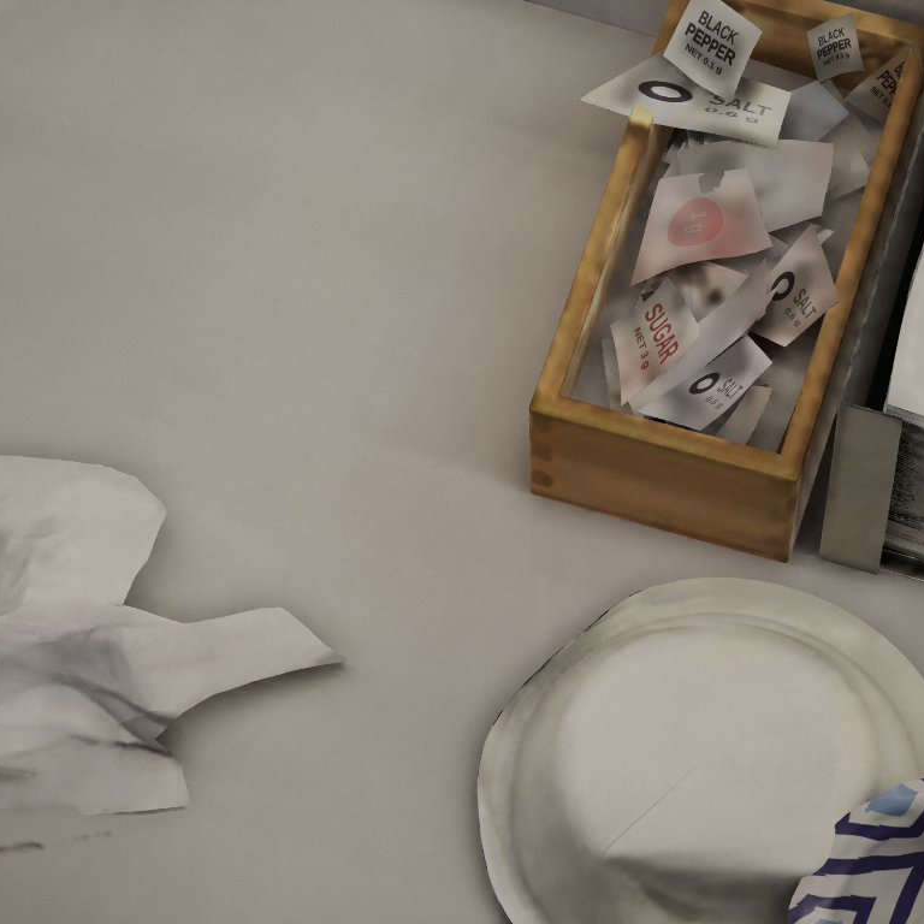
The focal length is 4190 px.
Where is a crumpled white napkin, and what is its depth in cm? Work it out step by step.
Position in the image: (23, 646)
Edges: (122, 473), (122, 812)
Size in pixels = 812 - 473 = 339 px
Real size ≈ 11.2 cm
Distance from the camera = focal length * real size / size in pixels = 4190 * 11.2 / 339 = 138.4 cm
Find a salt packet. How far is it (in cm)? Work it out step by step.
Position in the image: (816, 295)
Edges: (764, 336), (826, 259)
Size in pixels = sqrt((826 - 764)^2 + (336 - 259)^2) = 99 px
Real size ≈ 3.3 cm
Distance from the camera = focal length * real size / size in pixels = 4190 * 3.3 / 99 = 139.7 cm
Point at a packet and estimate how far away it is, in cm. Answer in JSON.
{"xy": [685, 238], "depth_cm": 137.3}
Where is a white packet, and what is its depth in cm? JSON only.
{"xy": [800, 196], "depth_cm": 137.8}
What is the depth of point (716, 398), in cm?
134.3
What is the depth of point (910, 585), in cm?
137.9
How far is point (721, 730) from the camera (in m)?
1.316
